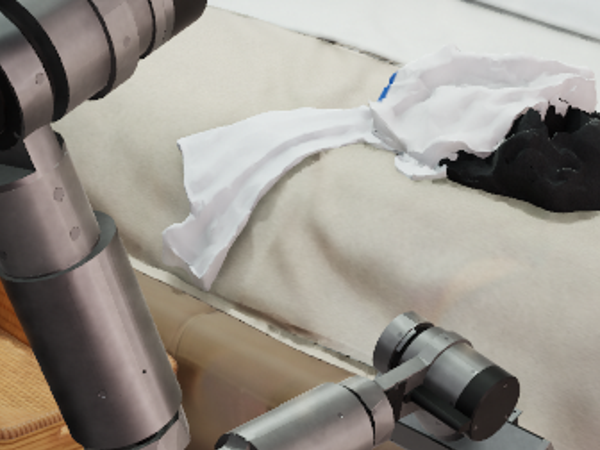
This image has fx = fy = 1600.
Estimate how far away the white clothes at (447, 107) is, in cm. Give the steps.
Physical size: about 24.8 cm
Edges: (378, 137), (560, 61)
Size in pixels = sqrt((560 - 378)^2 + (137 - 61)^2) = 197 px
Depth = focal length * physical size / size in pixels = 1600 * 24.8 / 197 = 201.4 cm
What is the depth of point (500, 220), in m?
1.92
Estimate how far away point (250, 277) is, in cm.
205.6
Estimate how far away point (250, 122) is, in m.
2.10
